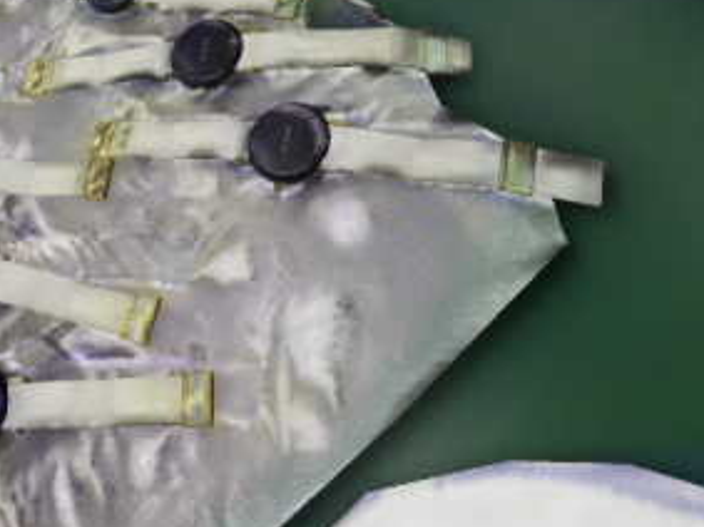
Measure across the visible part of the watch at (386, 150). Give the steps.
True size ≈ 21.2 cm
Edge pixels: (92, 137), (601, 161)
Size in the image = √((601 − 92)² + (161 − 137)²) = 510 px
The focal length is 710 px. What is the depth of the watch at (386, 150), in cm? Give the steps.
Depth = focal length × true size / size in the image = 710 × 21.2 / 510 = 29.5 cm
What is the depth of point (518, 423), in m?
0.241
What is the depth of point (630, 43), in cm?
27.9
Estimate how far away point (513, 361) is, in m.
0.249
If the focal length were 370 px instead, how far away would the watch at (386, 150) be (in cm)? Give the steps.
Depth = focal length × true size / size in the image = 370 × 21.2 / 510 = 15.4 cm
